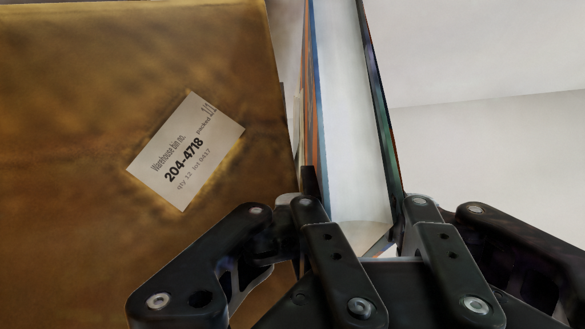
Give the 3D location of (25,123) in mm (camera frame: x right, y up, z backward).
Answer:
(-139, 21, -174)

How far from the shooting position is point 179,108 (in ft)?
0.610

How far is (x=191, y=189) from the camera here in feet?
0.571

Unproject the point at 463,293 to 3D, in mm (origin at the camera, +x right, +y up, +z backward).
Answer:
(39, -29, -76)

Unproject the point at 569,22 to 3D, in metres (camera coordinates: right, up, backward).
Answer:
(0.267, 0.137, -0.321)

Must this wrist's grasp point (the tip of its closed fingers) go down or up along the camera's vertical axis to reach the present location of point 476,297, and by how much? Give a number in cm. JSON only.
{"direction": "down", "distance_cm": 2.1}

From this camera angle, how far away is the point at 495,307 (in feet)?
0.238

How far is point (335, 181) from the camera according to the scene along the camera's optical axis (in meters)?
0.138

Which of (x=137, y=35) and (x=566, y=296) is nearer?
(x=566, y=296)

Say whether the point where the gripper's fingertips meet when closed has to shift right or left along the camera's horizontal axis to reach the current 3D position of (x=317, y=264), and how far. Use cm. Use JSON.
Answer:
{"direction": "left", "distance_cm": 1.9}

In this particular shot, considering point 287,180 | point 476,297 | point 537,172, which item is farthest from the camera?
point 537,172

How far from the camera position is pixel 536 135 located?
487mm

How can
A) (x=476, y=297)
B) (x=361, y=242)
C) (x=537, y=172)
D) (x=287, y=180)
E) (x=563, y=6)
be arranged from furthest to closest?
(x=537, y=172) > (x=563, y=6) > (x=287, y=180) > (x=361, y=242) > (x=476, y=297)

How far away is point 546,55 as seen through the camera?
1.261 feet

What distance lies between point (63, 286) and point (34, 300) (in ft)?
0.043

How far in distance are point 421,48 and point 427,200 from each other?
245mm

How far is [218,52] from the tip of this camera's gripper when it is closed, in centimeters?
10.8

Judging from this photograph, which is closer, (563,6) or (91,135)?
(91,135)

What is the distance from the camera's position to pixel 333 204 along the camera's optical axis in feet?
0.438

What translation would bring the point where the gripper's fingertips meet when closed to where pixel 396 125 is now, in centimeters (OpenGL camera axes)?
(11.9, 6.4, -29.1)

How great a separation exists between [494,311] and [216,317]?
0.061 meters

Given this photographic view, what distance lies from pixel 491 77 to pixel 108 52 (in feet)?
1.400

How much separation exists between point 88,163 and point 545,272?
197 millimetres

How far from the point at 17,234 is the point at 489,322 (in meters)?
0.195

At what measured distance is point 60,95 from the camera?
17.9 centimetres

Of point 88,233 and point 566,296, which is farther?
point 88,233

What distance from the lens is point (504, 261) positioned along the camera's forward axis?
0.389 ft
